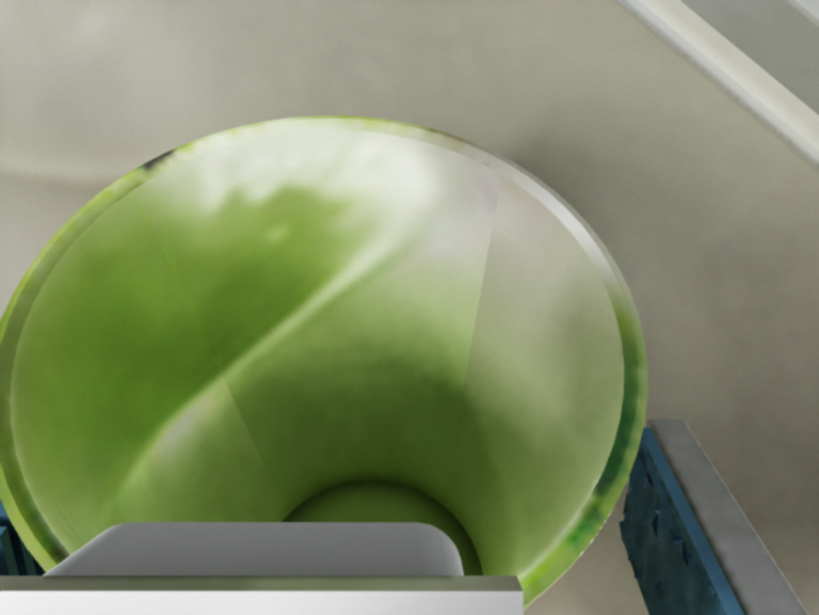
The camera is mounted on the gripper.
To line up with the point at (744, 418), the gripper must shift right.
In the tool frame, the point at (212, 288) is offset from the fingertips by two centimetres left, three centimetres up and one centimetre forward.
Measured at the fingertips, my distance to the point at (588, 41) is fifteen centimetres.
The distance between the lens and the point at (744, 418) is twenty-one centimetres.
